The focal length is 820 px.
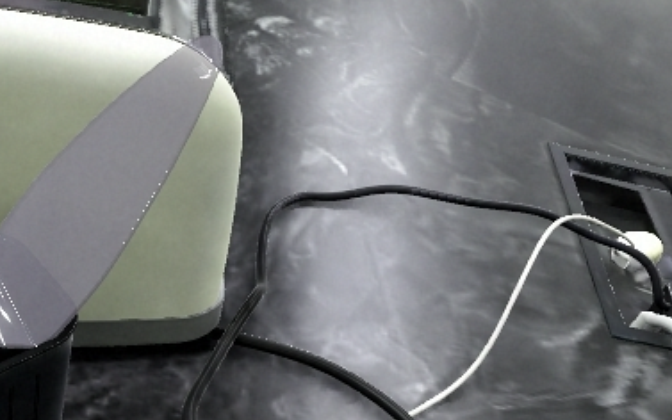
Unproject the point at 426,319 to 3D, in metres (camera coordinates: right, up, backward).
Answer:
(0.054, -0.066, -0.495)

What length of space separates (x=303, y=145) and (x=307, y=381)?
225 millimetres

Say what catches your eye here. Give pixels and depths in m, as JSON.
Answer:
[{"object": "grey utensil", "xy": [139, 127], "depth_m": 0.271}]

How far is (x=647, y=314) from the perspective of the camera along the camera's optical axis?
0.535m

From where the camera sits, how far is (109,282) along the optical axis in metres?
0.379

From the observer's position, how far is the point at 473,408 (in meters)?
0.449

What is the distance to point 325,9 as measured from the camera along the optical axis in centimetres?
80.8

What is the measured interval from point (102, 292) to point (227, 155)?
0.092 m

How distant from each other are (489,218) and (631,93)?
1.056 feet

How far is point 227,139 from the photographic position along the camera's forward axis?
0.352m

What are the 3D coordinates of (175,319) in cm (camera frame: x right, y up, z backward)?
(-8.1, -5.5, -40.7)

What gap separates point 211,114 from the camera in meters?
0.340

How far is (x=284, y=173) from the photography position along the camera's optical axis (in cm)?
57.4

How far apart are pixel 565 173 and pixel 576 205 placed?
0.043 meters

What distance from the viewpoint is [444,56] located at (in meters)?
0.791
